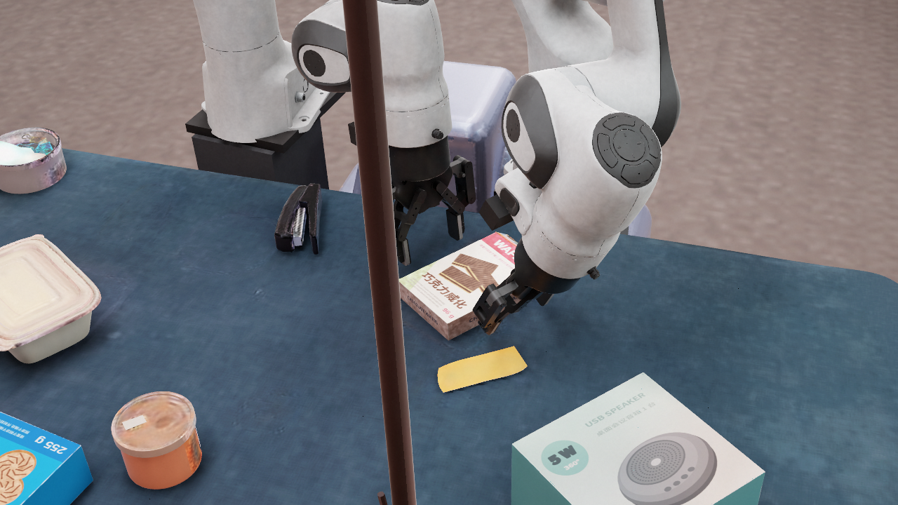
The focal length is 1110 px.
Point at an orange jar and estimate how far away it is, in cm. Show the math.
Position in the image: (140, 472)
Edge pixels: (128, 474), (201, 451)
Size in pixels = √((201 − 128)² + (474 − 451)²) = 77 px
Actual size ≈ 7.4 cm
Depth = focal length × actual size / size in pixels = 1110 × 7.4 / 77 = 106.7 cm
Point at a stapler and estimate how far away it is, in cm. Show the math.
Position in the image: (291, 225)
Edge pixels: (279, 216), (319, 219)
Size in pixels = √((319 − 279)² + (219 − 216)²) = 40 px
Actual size ≈ 5.3 cm
Depth = focal length × actual size / size in pixels = 1110 × 5.3 / 40 = 147.1 cm
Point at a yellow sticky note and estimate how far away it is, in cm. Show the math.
Position in the image: (452, 380)
Edge pixels: (437, 379), (521, 358)
Size in pixels = √((521 − 437)² + (379 − 358)²) = 87 px
Actual size ≈ 9.9 cm
Depth = focal length × actual size / size in pixels = 1110 × 9.9 / 87 = 126.3 cm
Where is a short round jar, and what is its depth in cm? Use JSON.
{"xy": [29, 185], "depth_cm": 154.3}
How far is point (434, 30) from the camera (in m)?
1.207
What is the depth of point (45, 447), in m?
1.094
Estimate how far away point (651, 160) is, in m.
0.994
